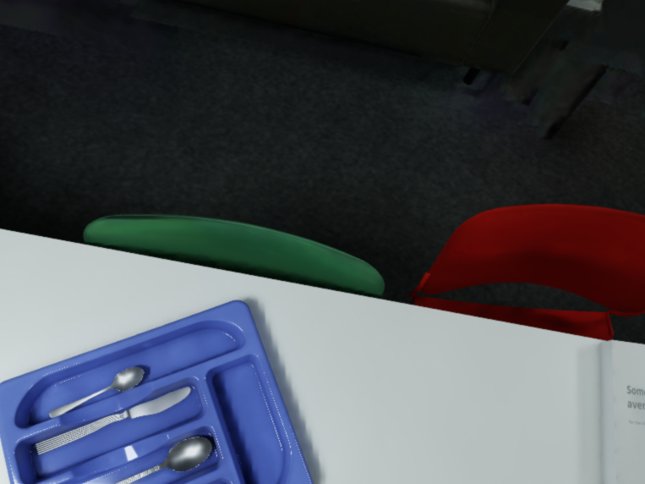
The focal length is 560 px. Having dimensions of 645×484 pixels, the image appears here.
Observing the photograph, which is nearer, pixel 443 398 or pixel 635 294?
pixel 443 398

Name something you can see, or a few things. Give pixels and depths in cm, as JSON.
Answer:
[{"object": "red chair", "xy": [633, 250], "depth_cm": 103.0}, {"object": "spoon", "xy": [196, 448], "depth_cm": 75.4}, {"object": "ribbed knife", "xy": [163, 403], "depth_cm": 76.6}, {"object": "blue cutlery holder", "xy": [171, 359], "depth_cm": 79.1}, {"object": "steel teaspoon", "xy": [125, 380], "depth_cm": 77.0}]

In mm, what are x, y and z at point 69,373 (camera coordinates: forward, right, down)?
(747, -341, 178)

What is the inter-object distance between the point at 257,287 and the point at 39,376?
316 mm

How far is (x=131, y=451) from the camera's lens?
2.422ft

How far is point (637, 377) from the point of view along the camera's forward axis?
2.797ft

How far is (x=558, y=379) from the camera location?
86.8cm

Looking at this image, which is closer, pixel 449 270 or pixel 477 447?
pixel 477 447

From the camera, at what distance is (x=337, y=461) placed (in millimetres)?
781

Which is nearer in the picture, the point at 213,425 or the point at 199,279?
the point at 213,425

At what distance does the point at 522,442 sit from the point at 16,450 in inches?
27.31

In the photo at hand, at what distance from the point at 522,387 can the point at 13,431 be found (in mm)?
711

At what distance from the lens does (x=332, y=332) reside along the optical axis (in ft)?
2.755

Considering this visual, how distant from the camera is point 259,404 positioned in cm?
78.9

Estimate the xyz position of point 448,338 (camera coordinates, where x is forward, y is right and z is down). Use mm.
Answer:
(864, 195, 150)

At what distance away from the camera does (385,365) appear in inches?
32.90

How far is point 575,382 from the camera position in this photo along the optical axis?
0.871 m

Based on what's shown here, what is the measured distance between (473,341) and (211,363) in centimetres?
40.2
